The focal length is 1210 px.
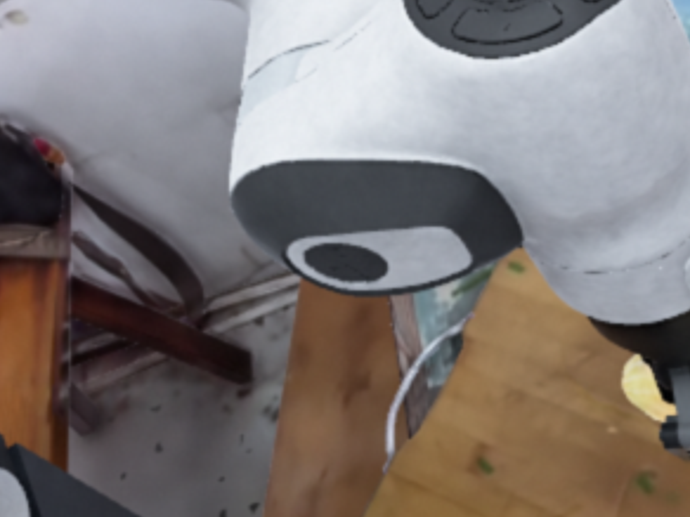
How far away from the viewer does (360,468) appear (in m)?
1.212

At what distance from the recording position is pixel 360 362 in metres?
1.272

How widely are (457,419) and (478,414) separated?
0.015 meters

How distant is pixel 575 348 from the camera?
845mm

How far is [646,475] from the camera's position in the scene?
783 mm

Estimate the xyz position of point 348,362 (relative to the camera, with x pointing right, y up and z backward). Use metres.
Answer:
(0.003, -0.108, -1.278)

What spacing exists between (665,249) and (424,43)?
0.134 metres

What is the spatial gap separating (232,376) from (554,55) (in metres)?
1.477

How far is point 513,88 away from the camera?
1.259 ft

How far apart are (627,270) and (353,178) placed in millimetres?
115

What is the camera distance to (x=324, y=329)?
1310 millimetres

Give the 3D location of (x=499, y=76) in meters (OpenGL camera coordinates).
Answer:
(0.048, 0.057, -0.381)

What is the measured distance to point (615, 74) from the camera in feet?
1.268

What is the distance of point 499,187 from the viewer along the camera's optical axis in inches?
16.93
